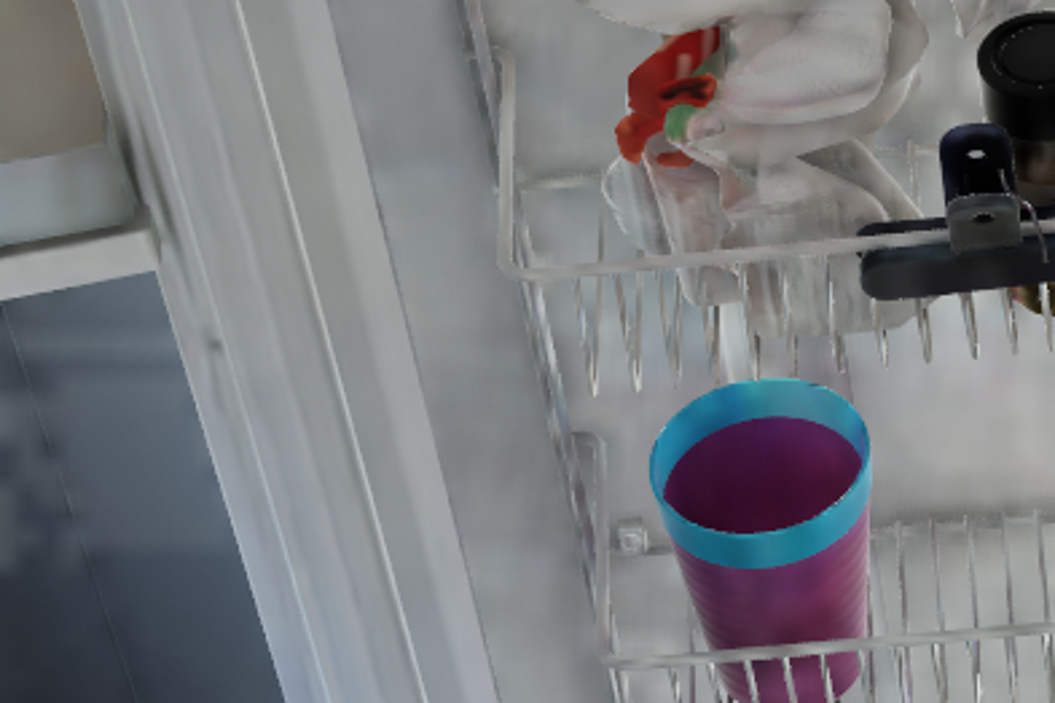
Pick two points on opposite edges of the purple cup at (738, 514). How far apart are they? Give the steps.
True size ≈ 7.3 cm
Edges: (663, 521), (869, 503)
Size in pixels = sqrt((869 - 663)^2 + (521 - 503)^2) = 207 px
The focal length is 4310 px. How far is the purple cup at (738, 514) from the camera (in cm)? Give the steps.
Depth = focal length * true size / size in pixels = 4310 * 7.3 / 207 = 152.0 cm
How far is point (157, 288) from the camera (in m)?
2.001
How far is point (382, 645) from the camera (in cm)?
174.8
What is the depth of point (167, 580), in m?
2.123
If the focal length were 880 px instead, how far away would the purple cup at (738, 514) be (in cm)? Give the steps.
Depth = focal length * true size / size in pixels = 880 * 7.3 / 207 = 31.0 cm
